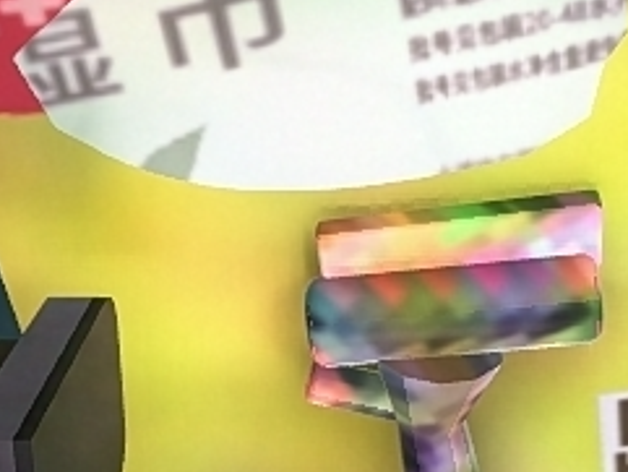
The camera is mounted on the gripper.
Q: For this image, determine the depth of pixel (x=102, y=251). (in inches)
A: 6.6 in
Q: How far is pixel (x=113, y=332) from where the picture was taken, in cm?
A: 14.6 cm
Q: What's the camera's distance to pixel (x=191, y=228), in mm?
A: 166 mm
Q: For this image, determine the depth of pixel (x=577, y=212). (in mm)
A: 157 mm
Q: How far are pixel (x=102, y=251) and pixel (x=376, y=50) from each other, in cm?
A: 4.5 cm
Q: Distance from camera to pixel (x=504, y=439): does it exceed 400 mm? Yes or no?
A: no
